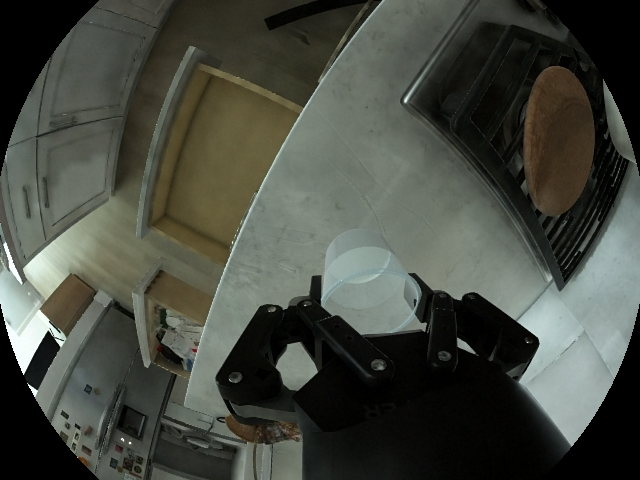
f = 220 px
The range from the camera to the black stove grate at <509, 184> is 6 inches.
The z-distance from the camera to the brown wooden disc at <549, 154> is 5 inches.
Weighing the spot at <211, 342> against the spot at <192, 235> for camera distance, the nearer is the spot at <211, 342>.
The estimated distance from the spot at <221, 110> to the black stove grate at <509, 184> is 23 inches.
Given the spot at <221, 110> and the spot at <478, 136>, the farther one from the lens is the spot at <221, 110>.
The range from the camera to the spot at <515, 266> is 11 inches.
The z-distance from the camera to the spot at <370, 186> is 9 inches.
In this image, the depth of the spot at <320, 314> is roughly 4 inches.
